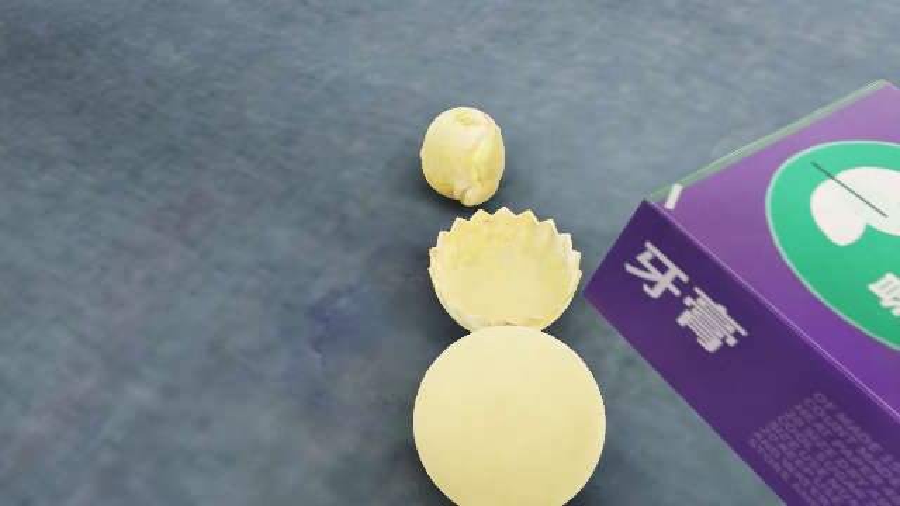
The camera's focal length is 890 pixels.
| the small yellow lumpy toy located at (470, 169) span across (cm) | 3.0 |
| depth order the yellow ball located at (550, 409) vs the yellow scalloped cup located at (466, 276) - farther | yellow scalloped cup |
